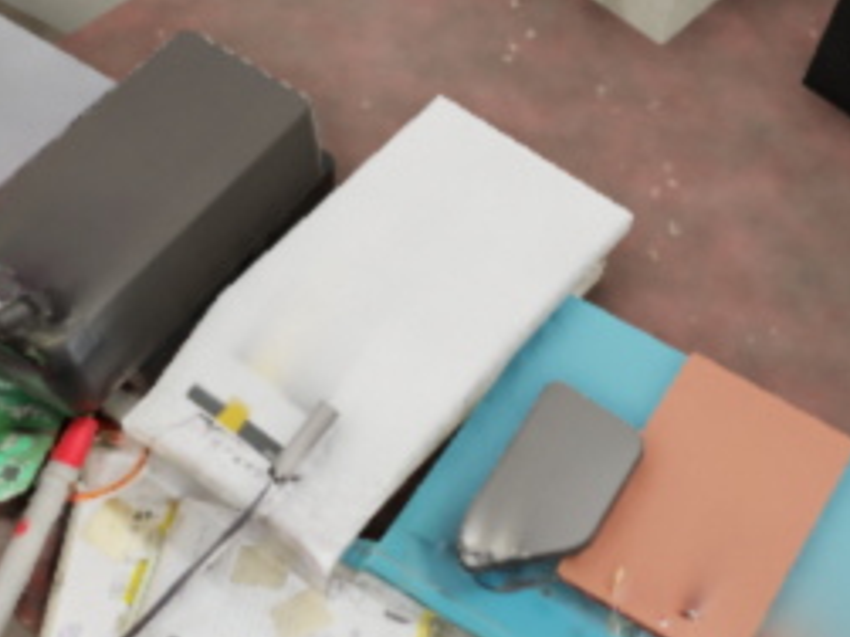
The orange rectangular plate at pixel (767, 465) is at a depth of 42.7 centimetres.
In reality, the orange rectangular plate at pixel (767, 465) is 6.0 centimetres wide.
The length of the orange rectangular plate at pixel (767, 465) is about 9.6 centimetres.
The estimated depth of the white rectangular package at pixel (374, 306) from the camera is 43.8 centimetres.
